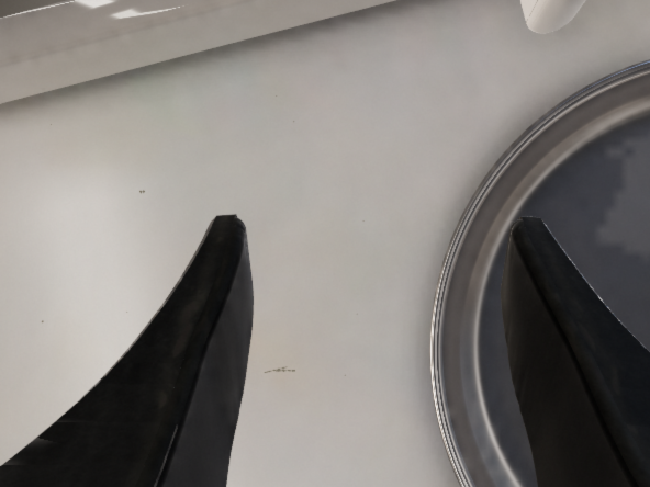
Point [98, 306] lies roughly 0.24 m from the fingertips.
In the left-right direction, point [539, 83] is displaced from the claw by 0.08 m to the right.
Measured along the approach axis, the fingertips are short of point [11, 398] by 0.10 m.
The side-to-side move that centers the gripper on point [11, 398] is 0.16 m to the left.
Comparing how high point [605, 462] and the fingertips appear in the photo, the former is lower.
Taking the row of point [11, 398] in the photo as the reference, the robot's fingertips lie above it.
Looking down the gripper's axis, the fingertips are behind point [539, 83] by 0.19 m.
